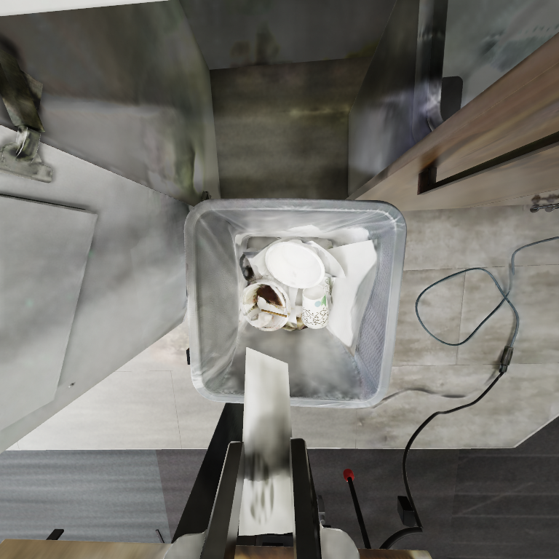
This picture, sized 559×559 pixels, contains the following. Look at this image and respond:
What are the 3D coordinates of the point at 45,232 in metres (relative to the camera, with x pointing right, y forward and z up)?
(-0.286, 0.251, 0.057)

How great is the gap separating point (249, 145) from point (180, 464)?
5.400ft

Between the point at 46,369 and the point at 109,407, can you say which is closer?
the point at 46,369

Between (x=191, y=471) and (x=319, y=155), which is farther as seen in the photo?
(x=191, y=471)

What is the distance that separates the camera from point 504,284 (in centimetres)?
90.5

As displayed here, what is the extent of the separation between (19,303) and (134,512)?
5.589ft

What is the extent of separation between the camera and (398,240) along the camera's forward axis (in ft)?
1.167

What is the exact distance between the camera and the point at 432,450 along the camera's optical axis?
105.9cm

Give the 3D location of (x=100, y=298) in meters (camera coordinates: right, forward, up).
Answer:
(-0.340, 0.390, -0.035)

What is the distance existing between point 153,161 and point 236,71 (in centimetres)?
67.9

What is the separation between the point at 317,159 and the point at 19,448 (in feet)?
7.133

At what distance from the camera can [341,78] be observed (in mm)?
795

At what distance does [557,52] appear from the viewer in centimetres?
13.2

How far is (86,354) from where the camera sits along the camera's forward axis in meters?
0.413

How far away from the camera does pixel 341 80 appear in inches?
31.34

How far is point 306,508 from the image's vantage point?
70 mm

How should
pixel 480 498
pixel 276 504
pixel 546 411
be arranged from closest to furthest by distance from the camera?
pixel 276 504
pixel 546 411
pixel 480 498
